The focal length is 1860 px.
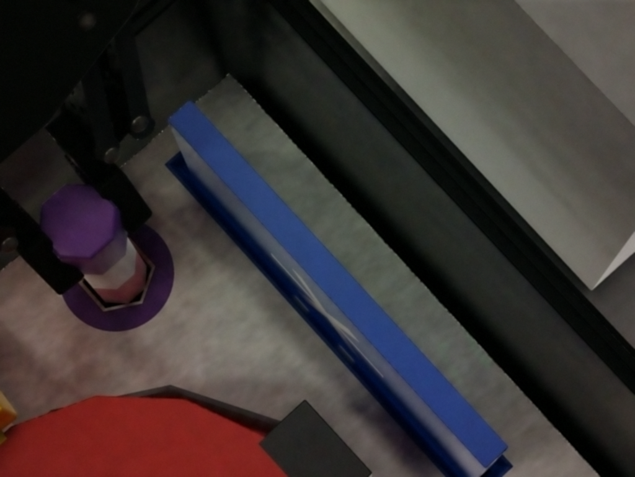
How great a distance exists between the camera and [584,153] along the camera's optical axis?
45.9cm

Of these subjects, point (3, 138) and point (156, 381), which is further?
point (156, 381)

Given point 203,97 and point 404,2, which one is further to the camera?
point 203,97

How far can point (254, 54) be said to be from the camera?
21.24 inches

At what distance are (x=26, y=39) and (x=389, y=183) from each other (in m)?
0.137

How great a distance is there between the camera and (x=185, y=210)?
1.744 feet

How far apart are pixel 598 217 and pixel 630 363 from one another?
49mm

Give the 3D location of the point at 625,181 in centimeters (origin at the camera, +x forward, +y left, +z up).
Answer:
(44.7, -7.4, 1.4)

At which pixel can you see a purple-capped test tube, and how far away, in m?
[98,244], 0.456 m

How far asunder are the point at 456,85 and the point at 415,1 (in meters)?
0.038

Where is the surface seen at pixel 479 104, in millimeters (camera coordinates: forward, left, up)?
(513, -45, 37)

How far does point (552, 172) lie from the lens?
500 millimetres

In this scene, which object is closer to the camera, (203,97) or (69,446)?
(69,446)

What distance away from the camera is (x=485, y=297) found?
1.700 ft

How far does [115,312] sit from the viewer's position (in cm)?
52.7

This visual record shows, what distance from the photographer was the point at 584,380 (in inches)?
19.41

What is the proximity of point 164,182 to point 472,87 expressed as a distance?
0.309ft

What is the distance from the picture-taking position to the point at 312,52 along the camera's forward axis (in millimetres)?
483
